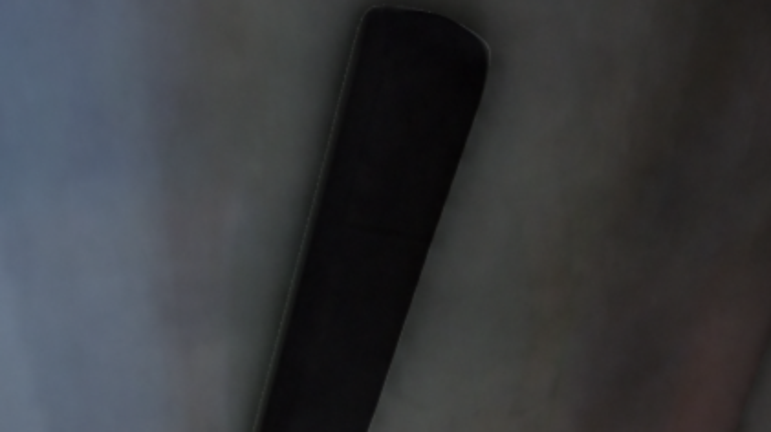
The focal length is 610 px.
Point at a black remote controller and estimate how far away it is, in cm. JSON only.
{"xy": [398, 198], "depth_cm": 21.2}
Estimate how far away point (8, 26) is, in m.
0.175
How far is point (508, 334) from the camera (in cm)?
28.7
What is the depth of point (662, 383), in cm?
34.1
